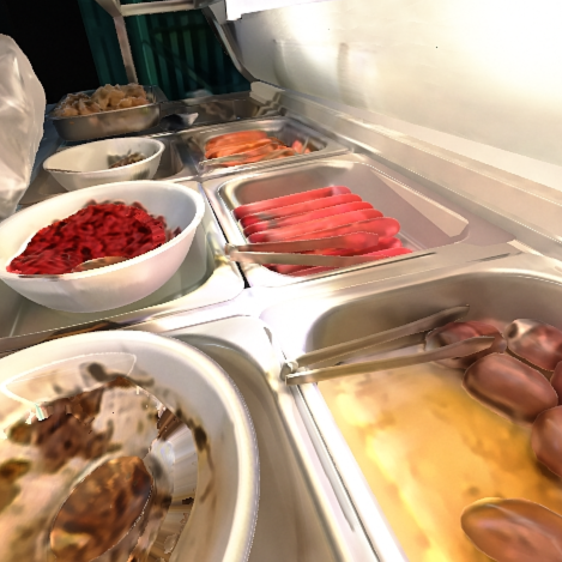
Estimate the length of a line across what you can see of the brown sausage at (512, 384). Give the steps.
True size ≈ 4.1 cm
Edges: (497, 413), (524, 364)
Apparent size = √((524 − 497)² + (413 − 364)²) = 56 px
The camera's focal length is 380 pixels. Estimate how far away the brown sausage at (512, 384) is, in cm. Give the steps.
Depth = focal length × true size / apparent size = 380 × 4.1 / 56 = 27.8 cm
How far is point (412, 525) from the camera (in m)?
0.224
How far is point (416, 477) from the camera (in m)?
0.247
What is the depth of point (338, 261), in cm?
39.0
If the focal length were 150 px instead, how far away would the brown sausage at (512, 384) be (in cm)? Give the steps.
Depth = focal length × true size / apparent size = 150 × 4.1 / 56 = 11.0 cm
